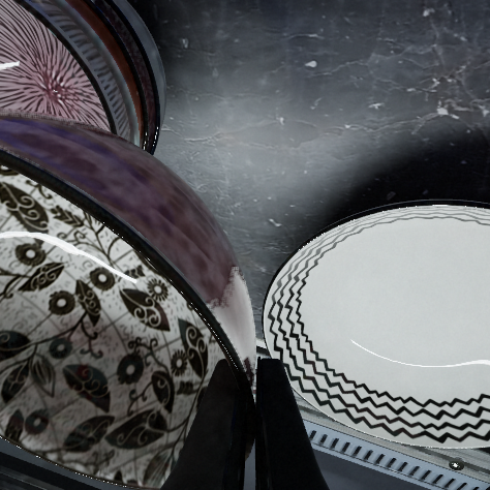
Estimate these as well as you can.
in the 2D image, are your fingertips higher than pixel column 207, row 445 yes
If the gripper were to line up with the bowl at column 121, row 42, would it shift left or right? left
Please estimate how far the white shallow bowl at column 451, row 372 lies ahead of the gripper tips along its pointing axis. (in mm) 144 millimeters
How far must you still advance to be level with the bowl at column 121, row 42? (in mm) 127 millimeters
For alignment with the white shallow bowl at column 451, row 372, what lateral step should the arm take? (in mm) right 143 millimeters
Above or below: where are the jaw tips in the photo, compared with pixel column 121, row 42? below
